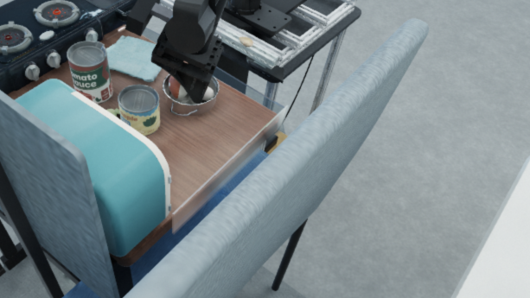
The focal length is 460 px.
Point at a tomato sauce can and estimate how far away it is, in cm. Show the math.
Location: (94, 76)
Edge pixels: (71, 77), (108, 68)
Span in the image = √((108 − 71)² + (77 − 68)²) = 38 px
True span ≈ 6.4 cm
Distance from the camera = focal length × true span ÷ span in the image = 460 × 6.4 ÷ 38 = 77.5 cm
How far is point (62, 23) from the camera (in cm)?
85.7
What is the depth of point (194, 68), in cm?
74.5
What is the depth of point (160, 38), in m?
0.729
